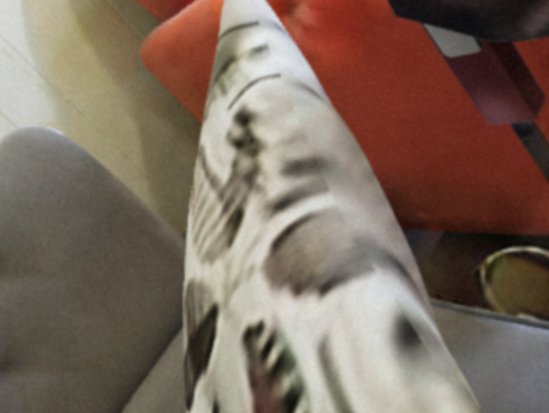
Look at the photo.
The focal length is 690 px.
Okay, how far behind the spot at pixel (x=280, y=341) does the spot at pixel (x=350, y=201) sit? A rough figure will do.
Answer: 0.03 m
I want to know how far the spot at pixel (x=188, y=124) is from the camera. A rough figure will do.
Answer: 1.22 m
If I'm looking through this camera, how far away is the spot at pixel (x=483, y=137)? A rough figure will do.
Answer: 0.66 m
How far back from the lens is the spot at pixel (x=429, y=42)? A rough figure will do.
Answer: 0.60 m
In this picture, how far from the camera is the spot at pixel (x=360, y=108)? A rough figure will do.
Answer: 0.74 m
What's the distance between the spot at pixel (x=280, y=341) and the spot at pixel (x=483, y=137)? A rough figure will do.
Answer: 0.51 m
